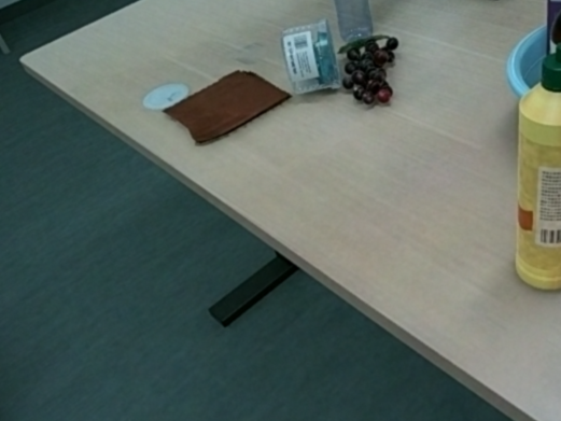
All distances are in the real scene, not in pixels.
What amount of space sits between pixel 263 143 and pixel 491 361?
46.8 centimetres

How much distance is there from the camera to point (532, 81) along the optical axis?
0.73 meters

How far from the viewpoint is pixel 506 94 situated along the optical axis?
2.691 ft

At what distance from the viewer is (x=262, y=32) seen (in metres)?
1.15

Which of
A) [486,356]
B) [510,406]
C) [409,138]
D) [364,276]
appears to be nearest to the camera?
[510,406]

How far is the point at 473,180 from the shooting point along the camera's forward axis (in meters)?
0.70

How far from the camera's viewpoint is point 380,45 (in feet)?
3.31

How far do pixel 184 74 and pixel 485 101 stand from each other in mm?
528

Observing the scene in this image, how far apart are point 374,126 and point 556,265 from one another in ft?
1.20

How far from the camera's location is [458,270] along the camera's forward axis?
607mm

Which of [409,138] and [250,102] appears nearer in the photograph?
[409,138]

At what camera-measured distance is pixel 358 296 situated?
24.25 inches

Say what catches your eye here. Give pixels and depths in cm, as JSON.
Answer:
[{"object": "clear jar", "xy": [298, 59], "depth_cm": 88.3}, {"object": "brown cloth", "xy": [220, 115], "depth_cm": 94.3}]

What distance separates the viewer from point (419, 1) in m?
1.10

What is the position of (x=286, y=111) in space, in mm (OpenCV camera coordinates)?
(13, -147, 922)

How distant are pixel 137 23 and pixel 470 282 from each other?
0.99m

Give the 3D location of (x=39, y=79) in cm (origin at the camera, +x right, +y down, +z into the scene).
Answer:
(-46.3, -25.4, 126.6)

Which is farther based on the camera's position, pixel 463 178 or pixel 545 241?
pixel 463 178
